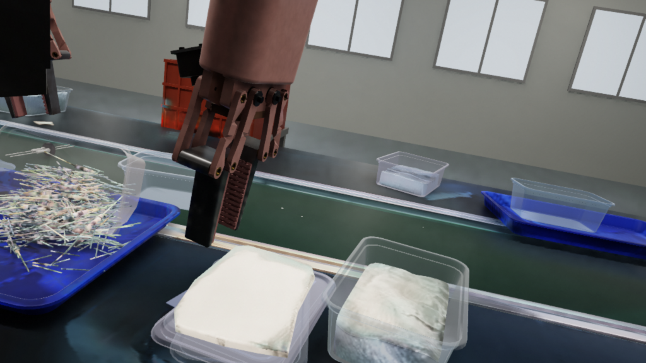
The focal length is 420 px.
Question: The clear tub seen at x=549, y=201 to the surface at x=175, y=262, how far? (Unit: inches)
Answer: 30

Question: From the camera, how far is the clear tub seen at x=549, y=201? (Unit: inches)
Answer: 36

Question: How much larger is the depth of the surface at x=257, y=230 than that of the surface at x=91, y=339? (Unit: inches)
Answer: 12

Question: Calculate the distance from the surface at x=480, y=303 to the surface at x=91, y=339. (Unit: inches)
Answer: 17

Question: Estimate the distance from the camera to the surface at x=4, y=11. (Unit: inches)
Answer: 6

Question: Which sits further from the lens, the surface at x=28, y=81 or the surface at x=480, y=303?
Answer: surface at x=480, y=303

Question: how about the surface at x=175, y=262, is it farther than 30 inches from the camera
Answer: no

Question: Find the distance between the surface at x=434, y=283 and the camera. (Unit: inches)
Answer: 20

